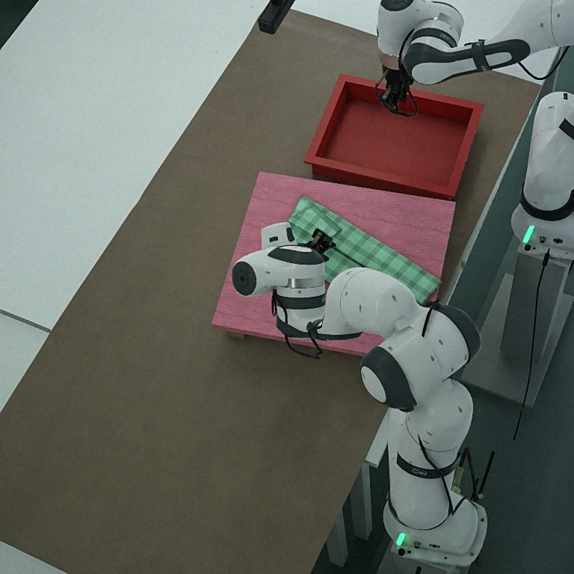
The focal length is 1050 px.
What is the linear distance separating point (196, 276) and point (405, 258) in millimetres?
514

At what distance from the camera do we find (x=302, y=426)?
7.680ft

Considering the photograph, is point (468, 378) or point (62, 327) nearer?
point (62, 327)

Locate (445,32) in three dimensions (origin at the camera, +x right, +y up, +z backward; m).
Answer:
(0.326, 0.524, -2.166)

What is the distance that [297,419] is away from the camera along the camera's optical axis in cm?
235.0

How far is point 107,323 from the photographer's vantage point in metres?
2.51

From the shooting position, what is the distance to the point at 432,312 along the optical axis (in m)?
1.78

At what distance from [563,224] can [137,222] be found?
1048mm

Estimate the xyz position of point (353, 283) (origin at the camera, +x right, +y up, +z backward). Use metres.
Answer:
(0.116, 0.006, -1.826)

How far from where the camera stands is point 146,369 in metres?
2.44

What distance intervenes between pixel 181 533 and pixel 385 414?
0.51 meters

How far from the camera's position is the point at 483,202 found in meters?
2.59

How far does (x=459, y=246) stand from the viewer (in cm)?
253.3

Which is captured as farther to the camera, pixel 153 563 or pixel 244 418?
pixel 244 418

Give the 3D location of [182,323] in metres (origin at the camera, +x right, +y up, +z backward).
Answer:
(-0.247, -0.088, -2.494)

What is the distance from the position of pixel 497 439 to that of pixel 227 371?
1022 millimetres

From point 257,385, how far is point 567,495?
1.09m

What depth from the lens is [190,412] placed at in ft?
7.81

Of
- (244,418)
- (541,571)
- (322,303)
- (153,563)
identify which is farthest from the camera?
(541,571)

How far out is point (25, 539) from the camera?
7.442 feet

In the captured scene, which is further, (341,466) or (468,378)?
(468,378)

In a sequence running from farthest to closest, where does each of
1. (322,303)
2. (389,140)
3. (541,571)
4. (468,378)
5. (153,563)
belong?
1. (468,378)
2. (541,571)
3. (389,140)
4. (153,563)
5. (322,303)

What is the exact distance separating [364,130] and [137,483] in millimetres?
1073
